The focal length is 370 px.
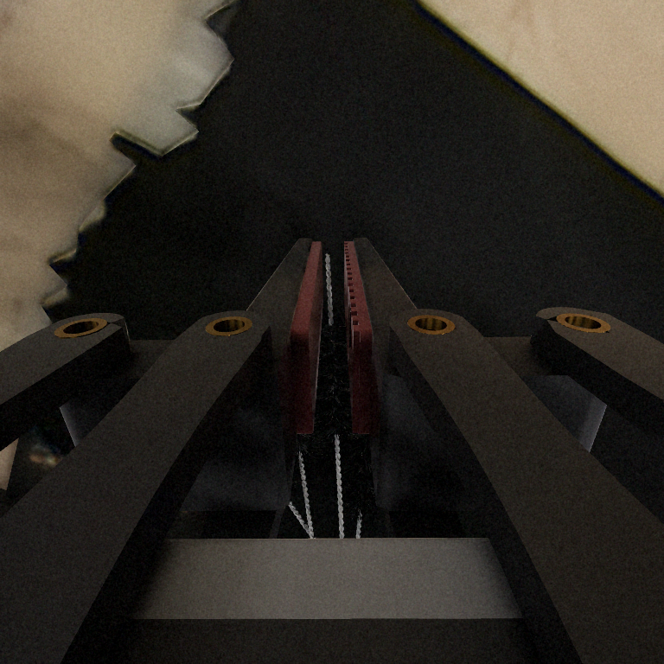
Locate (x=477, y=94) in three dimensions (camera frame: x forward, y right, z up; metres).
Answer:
(0.137, 0.053, 0.087)

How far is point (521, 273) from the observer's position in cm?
15.3

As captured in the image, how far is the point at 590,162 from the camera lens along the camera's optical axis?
14.8 cm

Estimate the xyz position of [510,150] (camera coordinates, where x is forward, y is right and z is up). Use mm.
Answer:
(142, 68, 69)

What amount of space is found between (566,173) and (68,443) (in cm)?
21.8

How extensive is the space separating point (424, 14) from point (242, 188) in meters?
0.087

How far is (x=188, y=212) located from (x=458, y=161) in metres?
0.100

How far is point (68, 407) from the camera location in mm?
49

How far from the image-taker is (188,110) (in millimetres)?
125

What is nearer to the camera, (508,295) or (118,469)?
(118,469)

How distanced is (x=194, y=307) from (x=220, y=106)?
0.226 ft

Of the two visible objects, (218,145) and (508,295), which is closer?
(218,145)

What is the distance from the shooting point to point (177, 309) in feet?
0.447

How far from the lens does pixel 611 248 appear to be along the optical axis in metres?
0.156

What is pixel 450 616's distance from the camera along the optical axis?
2.2cm

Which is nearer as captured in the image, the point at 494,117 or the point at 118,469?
the point at 118,469

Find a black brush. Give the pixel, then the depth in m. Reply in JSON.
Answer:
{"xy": [328, 330], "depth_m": 0.133}

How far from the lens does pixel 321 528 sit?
162 mm
